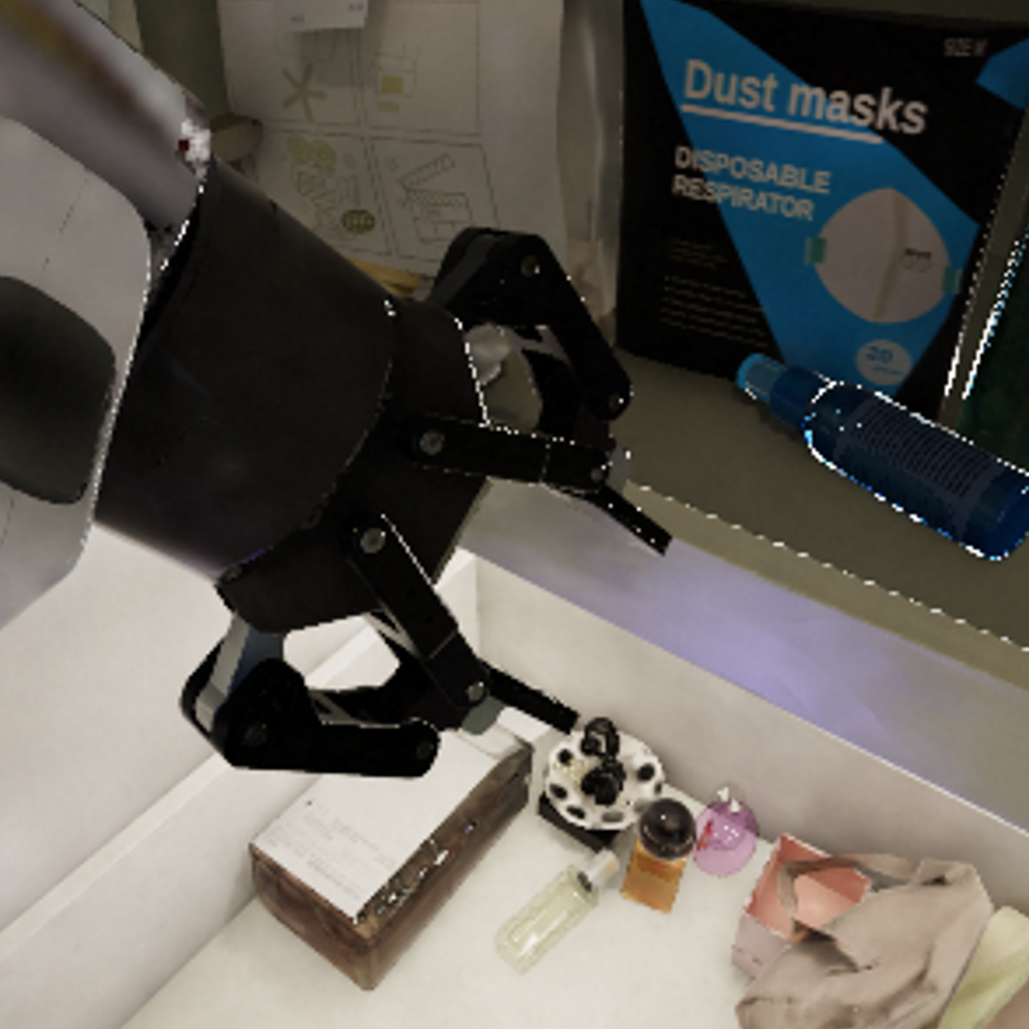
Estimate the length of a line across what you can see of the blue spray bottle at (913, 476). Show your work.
Real size ≈ 3.2 cm
Opposite edges: (898, 506), (940, 427)
Size in the image = √((940 - 898)² + (506 - 427)²) = 89 px
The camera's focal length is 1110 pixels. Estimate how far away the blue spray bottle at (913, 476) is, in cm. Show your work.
Depth = focal length · real size / size in the image = 1110 · 3.2 / 89 = 39.9 cm
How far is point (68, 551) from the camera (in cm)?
14.3
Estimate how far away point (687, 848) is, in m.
0.827
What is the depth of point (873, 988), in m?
0.636
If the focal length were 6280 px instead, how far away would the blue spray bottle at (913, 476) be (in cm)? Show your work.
Depth = focal length · real size / size in the image = 6280 · 3.2 / 89 = 225.8 cm
